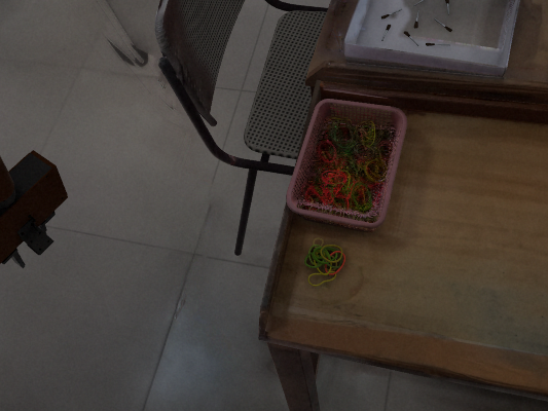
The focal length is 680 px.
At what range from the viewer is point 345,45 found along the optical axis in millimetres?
1220

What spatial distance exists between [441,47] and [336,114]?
253 millimetres

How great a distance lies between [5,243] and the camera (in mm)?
895

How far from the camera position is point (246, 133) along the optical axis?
1.509 meters

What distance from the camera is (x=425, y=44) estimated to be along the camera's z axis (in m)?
1.271

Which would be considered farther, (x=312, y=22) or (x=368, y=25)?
(x=312, y=22)

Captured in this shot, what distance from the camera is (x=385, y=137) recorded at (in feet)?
3.863

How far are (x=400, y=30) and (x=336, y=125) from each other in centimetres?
25.4

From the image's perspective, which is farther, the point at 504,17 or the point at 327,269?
the point at 504,17

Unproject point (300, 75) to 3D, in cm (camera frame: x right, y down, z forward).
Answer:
(6.2, -30.3, 157.6)

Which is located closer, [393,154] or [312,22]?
[393,154]

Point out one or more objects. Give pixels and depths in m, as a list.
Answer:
- pink plastic basket (401, 123): 1.143 m
- rubber bands (342, 186): 1.127 m

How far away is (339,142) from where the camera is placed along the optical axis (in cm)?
116.5

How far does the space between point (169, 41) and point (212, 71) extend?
19.3 centimetres

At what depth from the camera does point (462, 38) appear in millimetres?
1270

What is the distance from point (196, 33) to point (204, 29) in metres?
0.037

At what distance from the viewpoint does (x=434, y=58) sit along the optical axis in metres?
1.184

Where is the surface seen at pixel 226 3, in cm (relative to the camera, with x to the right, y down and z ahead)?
(-10.8, -46.1, 154.0)
